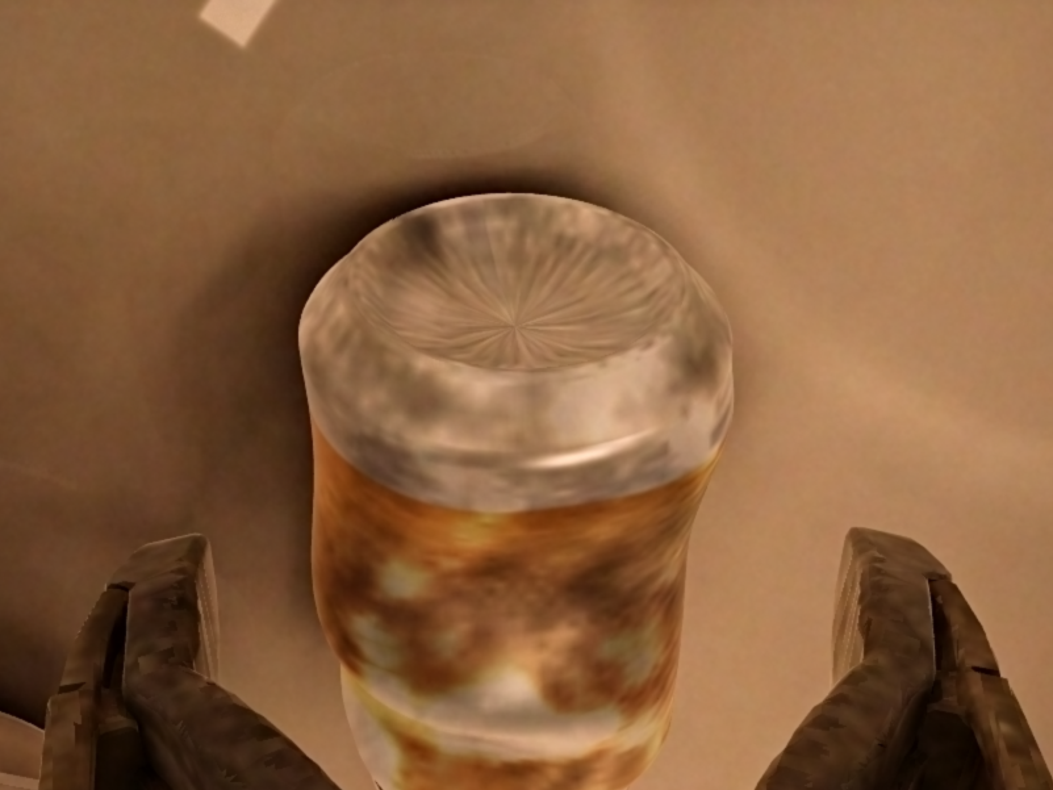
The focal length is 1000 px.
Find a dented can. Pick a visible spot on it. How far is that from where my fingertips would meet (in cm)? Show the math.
Where the fingertips would meet: at (519, 543), depth ≈ 17.7 cm
Dented can: at (542, 506), depth ≈ 12.4 cm
Ahead = object depth − fingertip depth = 12.4 − 17.7 = -5.3 cm
Right of the fingertips ≈ 0.1 cm
Down from the fingertips ≈ -1.1 cm
Distance = √(ahead² + right² + down²) = √((-5.3)² + 0.1² + (-1.1)²) = 5.4 cm
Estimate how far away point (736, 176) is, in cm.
17.0
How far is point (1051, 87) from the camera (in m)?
0.173
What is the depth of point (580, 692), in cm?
15.3
